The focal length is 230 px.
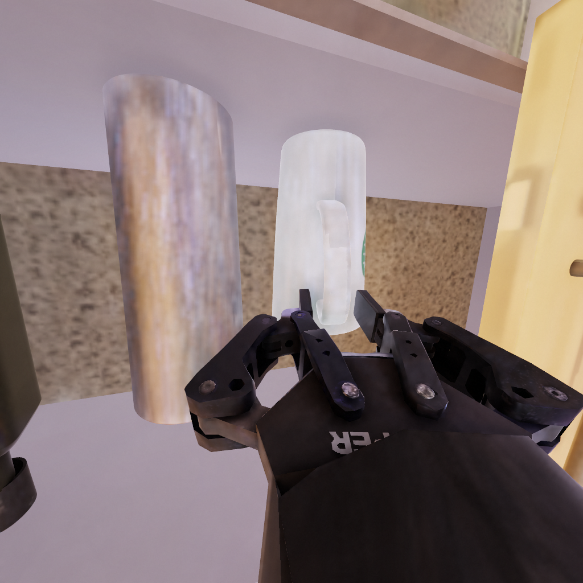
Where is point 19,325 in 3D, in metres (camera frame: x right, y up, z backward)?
(-0.186, -0.024, -0.155)

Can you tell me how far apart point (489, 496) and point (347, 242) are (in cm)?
11.2

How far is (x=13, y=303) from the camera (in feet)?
0.50

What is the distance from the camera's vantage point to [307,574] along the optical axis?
0.111ft

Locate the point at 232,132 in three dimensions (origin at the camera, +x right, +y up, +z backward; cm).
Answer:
(-3.8, 10.1, -14.4)

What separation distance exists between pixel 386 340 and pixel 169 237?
125 millimetres

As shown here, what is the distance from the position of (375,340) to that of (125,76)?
0.19 m

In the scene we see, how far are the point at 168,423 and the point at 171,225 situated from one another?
0.391 feet

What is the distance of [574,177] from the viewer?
10.6 centimetres

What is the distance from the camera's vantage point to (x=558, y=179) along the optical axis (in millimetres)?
102

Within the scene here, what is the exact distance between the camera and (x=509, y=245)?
0.12 meters

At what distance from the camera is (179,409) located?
139 mm

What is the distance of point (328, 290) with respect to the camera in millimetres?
128

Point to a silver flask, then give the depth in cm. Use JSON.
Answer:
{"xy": [155, 243], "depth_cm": 12.1}

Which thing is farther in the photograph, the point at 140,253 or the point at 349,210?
the point at 349,210

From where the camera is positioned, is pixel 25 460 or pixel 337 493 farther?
pixel 25 460

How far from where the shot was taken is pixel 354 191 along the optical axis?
0.547 feet

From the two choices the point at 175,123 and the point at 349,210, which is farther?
the point at 349,210
